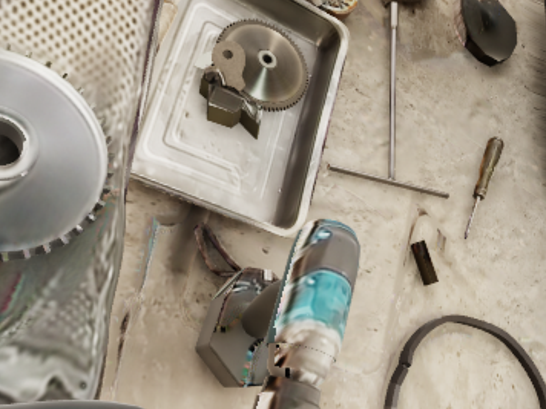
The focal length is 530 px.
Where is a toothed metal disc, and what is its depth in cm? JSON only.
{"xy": [266, 46], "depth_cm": 67.5}
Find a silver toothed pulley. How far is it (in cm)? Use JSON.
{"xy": [52, 169], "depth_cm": 25.4}
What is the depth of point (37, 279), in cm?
27.2
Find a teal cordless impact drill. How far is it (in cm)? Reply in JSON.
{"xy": [287, 353], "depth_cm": 38.2}
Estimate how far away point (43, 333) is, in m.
0.27
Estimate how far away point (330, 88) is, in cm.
68.8
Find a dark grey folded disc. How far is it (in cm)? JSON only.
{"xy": [485, 43], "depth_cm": 87.9}
